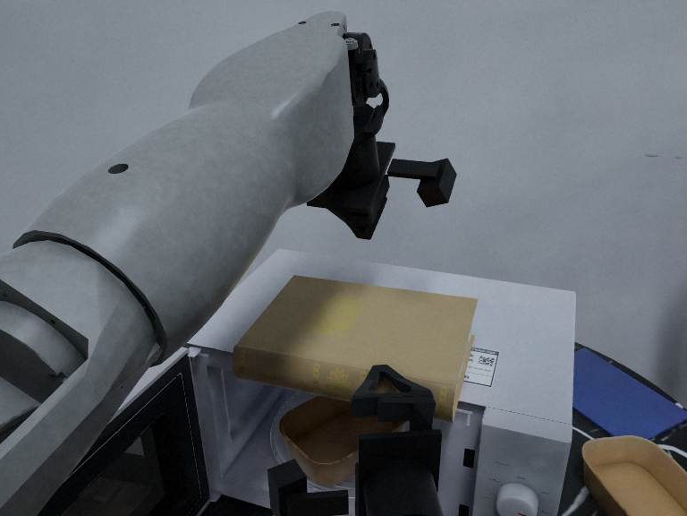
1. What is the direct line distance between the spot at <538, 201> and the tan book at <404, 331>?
About 66.7 centimetres apart.
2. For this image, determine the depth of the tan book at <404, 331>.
Around 61.8 centimetres.
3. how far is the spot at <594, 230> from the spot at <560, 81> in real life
Around 30.0 centimetres, point to point.
